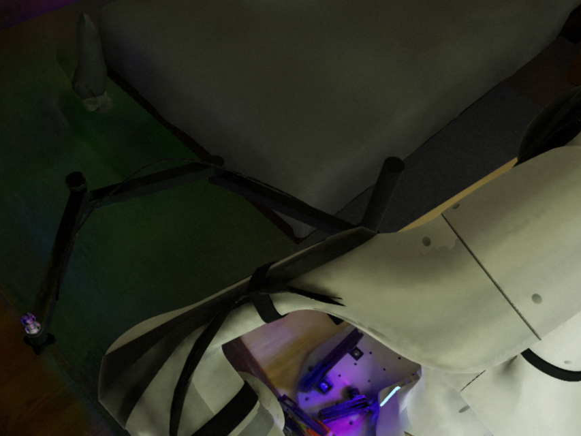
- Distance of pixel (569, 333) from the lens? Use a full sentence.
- The distance between the lens and pixel (569, 333) is 23.1in.
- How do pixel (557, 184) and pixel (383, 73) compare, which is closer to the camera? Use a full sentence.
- Pixel (557, 184) and pixel (383, 73) differ in depth, and the closer of them is pixel (557, 184).
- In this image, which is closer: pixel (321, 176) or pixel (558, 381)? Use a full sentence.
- Of the two, pixel (321, 176) and pixel (558, 381), the one nearest the camera is pixel (558, 381).
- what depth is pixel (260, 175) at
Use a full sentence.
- Pixel (260, 175) sits 74.4in from the camera.
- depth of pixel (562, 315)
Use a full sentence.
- In this image, the depth of pixel (562, 315) is roughly 15.2in.
